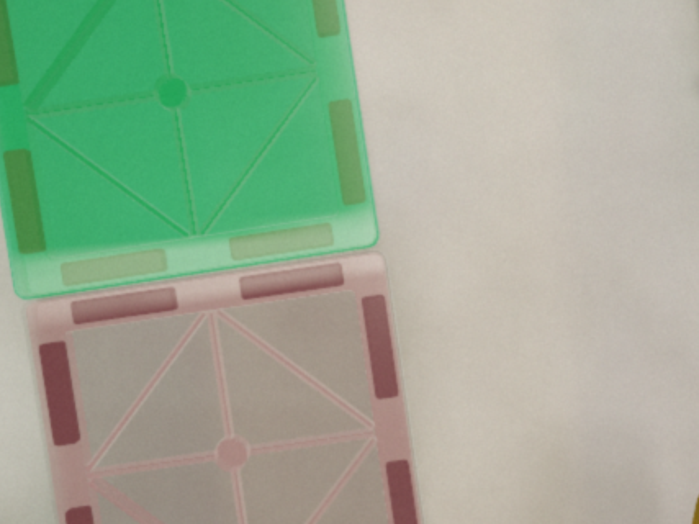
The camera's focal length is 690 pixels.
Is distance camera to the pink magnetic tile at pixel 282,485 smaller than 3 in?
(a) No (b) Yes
(a)

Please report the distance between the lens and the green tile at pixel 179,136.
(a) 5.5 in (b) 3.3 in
(a)

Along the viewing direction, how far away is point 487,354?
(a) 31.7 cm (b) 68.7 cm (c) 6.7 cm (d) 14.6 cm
(d)

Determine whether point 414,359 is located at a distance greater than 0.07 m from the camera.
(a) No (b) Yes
(b)

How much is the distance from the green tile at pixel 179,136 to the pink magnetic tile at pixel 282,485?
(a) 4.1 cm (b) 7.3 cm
(b)

